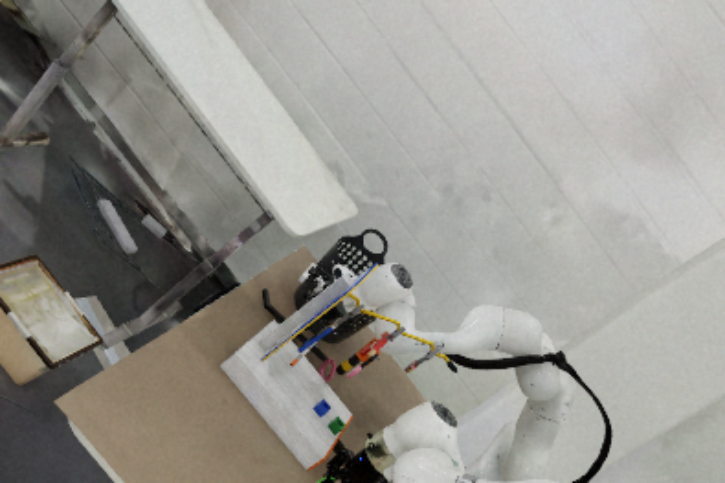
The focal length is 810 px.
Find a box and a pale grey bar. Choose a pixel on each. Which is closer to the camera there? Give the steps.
Box: at (24, 329), depth ≈ 239.4 cm
Pale grey bar: at (125, 243), depth ≈ 327.1 cm
Depths: 239.4 < 327.1
Closer to the camera: box
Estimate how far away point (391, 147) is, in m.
3.36
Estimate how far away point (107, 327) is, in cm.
295.3
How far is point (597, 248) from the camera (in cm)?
326.4
